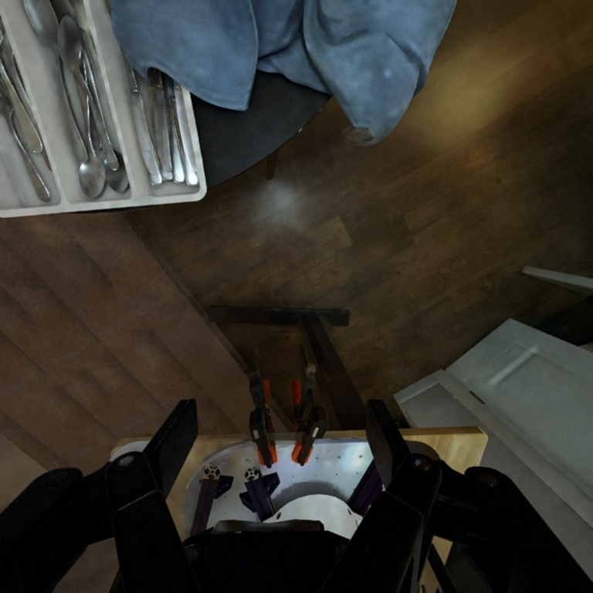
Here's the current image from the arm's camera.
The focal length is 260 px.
<question>how far do I still have to push forward to be even with the knife at (x=137, y=110)</question>
<answer>Approx. 10.9 in.</answer>
<question>Would you need to slide right to line up with the knife at (x=137, y=110)?</question>
<answer>Nope.</answer>
<question>To center the gripper on the point at (x=167, y=140), go left or right?</question>
<answer>Left.</answer>
